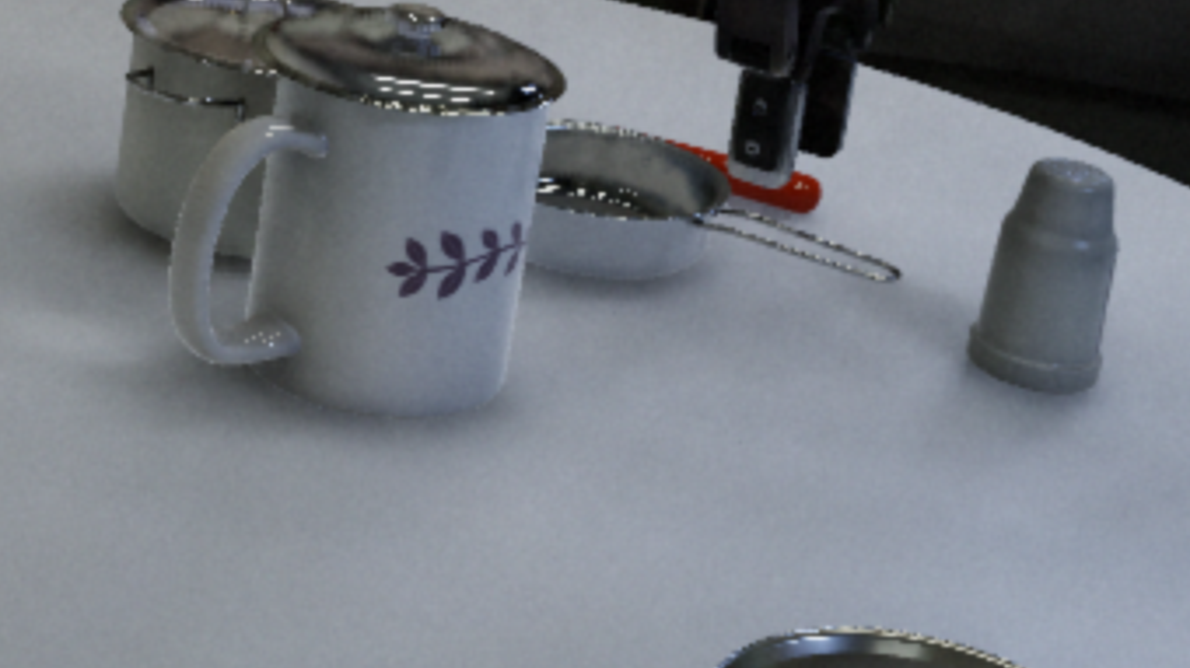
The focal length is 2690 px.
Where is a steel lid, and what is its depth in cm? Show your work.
Pixel: (509, 75)
Opposite edges: (262, 59), (548, 59)
Apparent size = 548 − 262 = 286 px
Physical size ≈ 8.9 cm
Distance = focal length × physical size ÷ apparent size = 2690 × 8.9 ÷ 286 = 83.7 cm
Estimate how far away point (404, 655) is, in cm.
66.5
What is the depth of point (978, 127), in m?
1.175
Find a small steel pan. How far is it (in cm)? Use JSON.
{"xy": [645, 229], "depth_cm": 92.2}
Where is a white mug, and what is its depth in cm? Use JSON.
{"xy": [355, 229], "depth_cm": 77.7}
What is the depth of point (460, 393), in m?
0.800
